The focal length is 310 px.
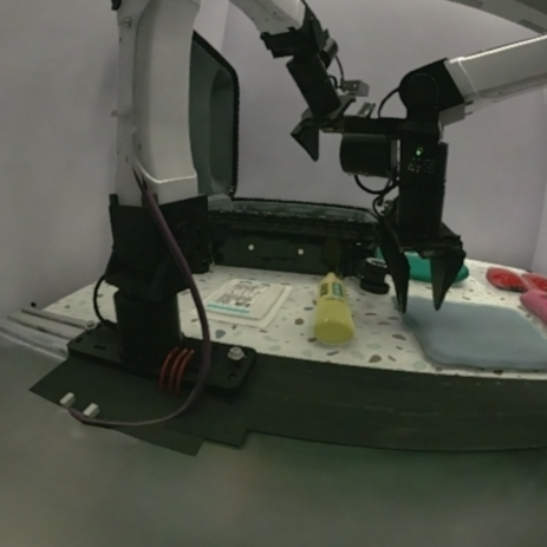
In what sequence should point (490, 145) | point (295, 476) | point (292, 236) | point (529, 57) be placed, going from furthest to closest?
point (490, 145)
point (292, 236)
point (529, 57)
point (295, 476)

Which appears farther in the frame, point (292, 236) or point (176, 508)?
point (292, 236)

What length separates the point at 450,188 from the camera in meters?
0.852

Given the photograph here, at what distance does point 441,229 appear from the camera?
328mm

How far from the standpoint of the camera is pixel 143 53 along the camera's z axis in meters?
0.178

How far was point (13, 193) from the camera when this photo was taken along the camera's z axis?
0.334m

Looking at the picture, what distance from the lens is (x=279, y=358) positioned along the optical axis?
29.6 centimetres

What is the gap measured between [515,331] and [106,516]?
0.519 meters

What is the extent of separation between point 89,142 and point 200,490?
0.582m

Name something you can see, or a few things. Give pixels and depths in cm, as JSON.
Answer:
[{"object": "yellow bottle", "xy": [327, 321], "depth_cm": 32.1}, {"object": "blue grey folded cloth", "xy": [467, 330], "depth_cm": 35.4}]

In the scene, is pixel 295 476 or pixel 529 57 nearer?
pixel 295 476

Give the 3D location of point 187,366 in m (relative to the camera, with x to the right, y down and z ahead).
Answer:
(-0.077, 0.080, 0.253)

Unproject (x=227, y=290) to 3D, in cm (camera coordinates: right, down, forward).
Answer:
(-6.8, 2.4, 44.7)

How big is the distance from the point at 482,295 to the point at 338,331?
40.7 cm

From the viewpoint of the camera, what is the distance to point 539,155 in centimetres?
72.9

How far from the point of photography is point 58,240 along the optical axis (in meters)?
0.442

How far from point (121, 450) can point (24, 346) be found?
0.716 feet

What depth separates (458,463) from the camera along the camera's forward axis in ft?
0.512
